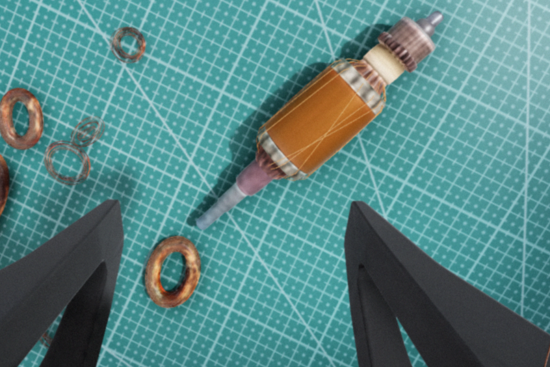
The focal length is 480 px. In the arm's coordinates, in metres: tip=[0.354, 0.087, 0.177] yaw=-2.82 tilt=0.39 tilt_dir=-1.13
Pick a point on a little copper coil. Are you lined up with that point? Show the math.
Little copper coil: at (134, 57)
Going straight down, the gripper lands at: (254, 129)
Offset right in the picture ≈ -0.062 m
Offset up in the picture ≈ 0.034 m
Picture right, in the arm's axes = (cos(yaw), sin(yaw)) = (cos(-2.82), sin(-2.82)) = (-0.949, -0.316)
Picture up, in the arm's axes = (-sin(yaw), cos(yaw)) = (0.316, -0.949)
Move = offset right × picture right + offset up × picture up = -0.062 × (-0.949, -0.316) + 0.034 × (0.316, -0.949) = (0.070, -0.013) m
Target = tip + move = (0.354, 0.087) + (0.070, -0.013) = (0.424, 0.074) m
Distance to move = √(0.070² + (-0.013)²) = 0.071 m
Lined up (within 0.02 m)? 0.071 ≥ 0.02, so no
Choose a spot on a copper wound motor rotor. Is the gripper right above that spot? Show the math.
Copper wound motor rotor: at (334, 121)
Going straight down, the gripper lands at: (254, 129)
Offset right in the picture ≈ 0.036 m
Offset up in the picture ≈ 0.011 m
Picture right, in the arm's axes = (cos(yaw), sin(yaw)) = (cos(-2.82), sin(-2.82)) = (-0.949, -0.316)
Picture up, in the arm's axes = (-sin(yaw), cos(yaw)) = (0.316, -0.949)
Move = offset right × picture right + offset up × picture up = 0.036 × (-0.949, -0.316) + 0.011 × (0.316, -0.949) = (-0.031, -0.022) m
Target = tip + move = (0.354, 0.087) + (-0.031, -0.022) = (0.323, 0.065) m
Distance to move = √((-0.031)² + (-0.022)²) = 0.038 m
Lined up (within 0.02 m)? 0.038 ≥ 0.02, so no
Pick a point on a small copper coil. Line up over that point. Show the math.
Small copper coil: at (12, 95)
Going straight down, the gripper lands at: (254, 129)
Offset right in the picture ≈ -0.125 m
Offset up in the picture ≈ 0.012 m
Picture right, in the arm's axes = (cos(yaw), sin(yaw)) = (cos(-2.82), sin(-2.82)) = (-0.949, -0.316)
Picture up, in the arm's axes = (-sin(yaw), cos(yaw)) = (0.316, -0.949)
Move = offset right × picture right + offset up × picture up = -0.125 × (-0.949, -0.316) + 0.012 × (0.316, -0.949) = (0.122, 0.028) m
Target = tip + move = (0.354, 0.087) + (0.122, 0.028) = (0.476, 0.115) m
Distance to move = √(0.122² + 0.028²) = 0.125 m
Lined up already (within 0.02 m)? 0.125 ≥ 0.02, so no
